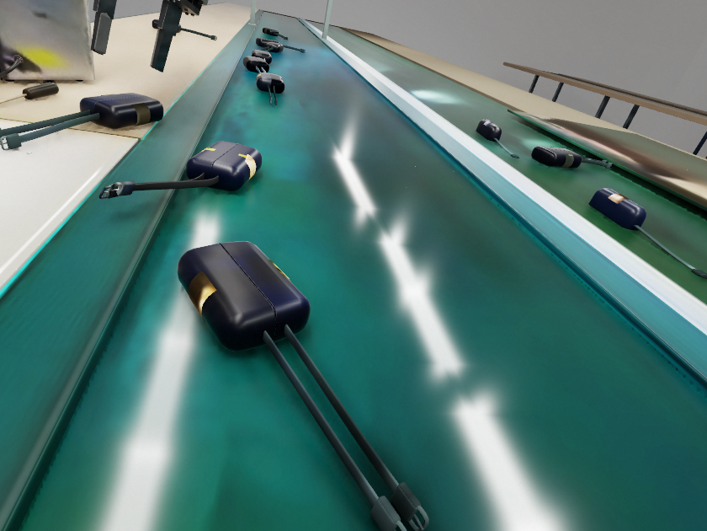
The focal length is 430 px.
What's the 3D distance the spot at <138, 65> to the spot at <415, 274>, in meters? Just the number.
0.793
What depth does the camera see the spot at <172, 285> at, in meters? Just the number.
0.286
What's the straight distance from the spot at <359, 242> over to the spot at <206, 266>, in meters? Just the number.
0.171
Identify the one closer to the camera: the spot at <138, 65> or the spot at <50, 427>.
spot at <50, 427>
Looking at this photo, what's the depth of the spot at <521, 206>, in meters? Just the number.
0.576
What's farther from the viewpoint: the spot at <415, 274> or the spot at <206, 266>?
spot at <415, 274>
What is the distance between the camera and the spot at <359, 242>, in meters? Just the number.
0.403
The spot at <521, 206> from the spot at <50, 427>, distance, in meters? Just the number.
0.552
